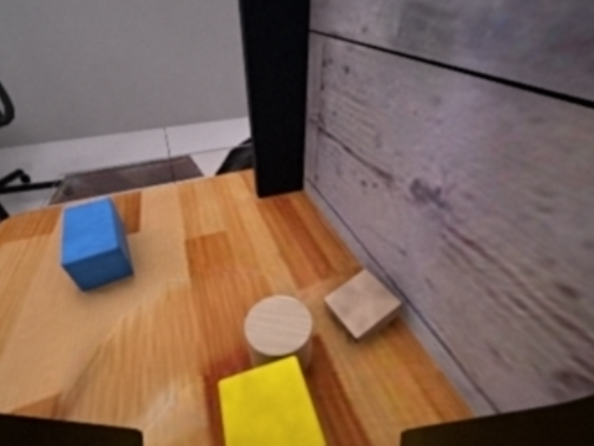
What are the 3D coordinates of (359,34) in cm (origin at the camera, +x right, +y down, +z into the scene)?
(3.1, -9.2, 14.2)

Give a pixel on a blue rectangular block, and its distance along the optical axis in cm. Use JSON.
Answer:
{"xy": [95, 250], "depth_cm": 16.7}

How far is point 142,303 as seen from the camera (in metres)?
0.17

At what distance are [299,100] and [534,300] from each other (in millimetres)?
187

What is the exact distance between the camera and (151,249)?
206mm

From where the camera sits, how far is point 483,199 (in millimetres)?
95

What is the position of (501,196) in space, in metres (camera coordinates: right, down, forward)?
(0.066, -0.008, 0.089)

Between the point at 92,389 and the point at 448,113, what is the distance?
0.19m

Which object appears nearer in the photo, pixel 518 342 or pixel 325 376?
pixel 518 342

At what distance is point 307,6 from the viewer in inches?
7.12

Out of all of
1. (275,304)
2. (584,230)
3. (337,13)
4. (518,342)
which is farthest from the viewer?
(337,13)

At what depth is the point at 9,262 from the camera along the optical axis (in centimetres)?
19.7

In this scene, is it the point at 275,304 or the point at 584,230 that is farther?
the point at 275,304

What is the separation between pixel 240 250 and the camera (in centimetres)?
20.4

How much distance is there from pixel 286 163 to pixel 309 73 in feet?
0.23

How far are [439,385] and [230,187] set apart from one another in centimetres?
22.6

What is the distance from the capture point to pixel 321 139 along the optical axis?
21.0 centimetres

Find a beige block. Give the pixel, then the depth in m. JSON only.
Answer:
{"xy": [350, 306], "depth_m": 0.151}

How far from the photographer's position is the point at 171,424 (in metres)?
0.12
